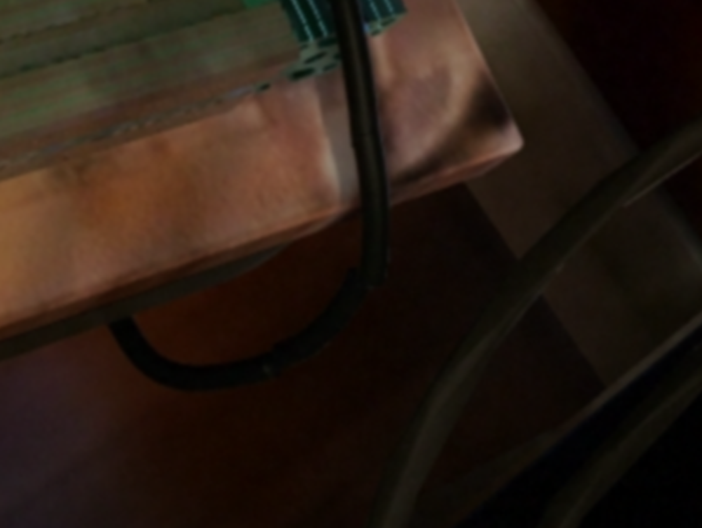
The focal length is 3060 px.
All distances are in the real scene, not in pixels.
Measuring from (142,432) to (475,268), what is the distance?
0.828 ft

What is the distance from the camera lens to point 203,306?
1647 mm

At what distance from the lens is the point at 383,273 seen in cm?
74.6

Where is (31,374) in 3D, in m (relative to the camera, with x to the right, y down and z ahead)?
(-0.165, 0.057, 1.577)

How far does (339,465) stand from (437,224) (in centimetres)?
17.1

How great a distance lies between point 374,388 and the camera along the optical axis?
1687 mm

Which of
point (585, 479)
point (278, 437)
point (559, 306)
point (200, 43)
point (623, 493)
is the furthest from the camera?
point (559, 306)

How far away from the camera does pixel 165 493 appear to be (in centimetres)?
159.4

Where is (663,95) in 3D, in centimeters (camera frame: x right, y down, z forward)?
(16.8, -9.1, 165.2)

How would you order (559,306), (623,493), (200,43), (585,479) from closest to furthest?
(585,479)
(200,43)
(623,493)
(559,306)

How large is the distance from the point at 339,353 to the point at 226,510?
124 millimetres

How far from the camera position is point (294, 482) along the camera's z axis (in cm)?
163.8

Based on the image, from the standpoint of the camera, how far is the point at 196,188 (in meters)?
0.75

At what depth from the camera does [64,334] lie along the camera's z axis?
0.79 metres

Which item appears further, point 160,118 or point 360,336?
point 360,336

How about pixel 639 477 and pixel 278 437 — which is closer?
pixel 639 477

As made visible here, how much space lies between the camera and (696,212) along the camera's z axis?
5.502 feet

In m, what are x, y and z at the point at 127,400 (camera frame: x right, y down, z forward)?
(-0.117, 0.071, 1.601)

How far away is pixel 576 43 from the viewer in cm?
167.7

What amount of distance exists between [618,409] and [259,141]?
0.11 m

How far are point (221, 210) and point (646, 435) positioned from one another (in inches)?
14.51

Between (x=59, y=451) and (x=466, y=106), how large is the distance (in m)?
0.80

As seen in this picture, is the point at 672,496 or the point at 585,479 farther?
the point at 672,496
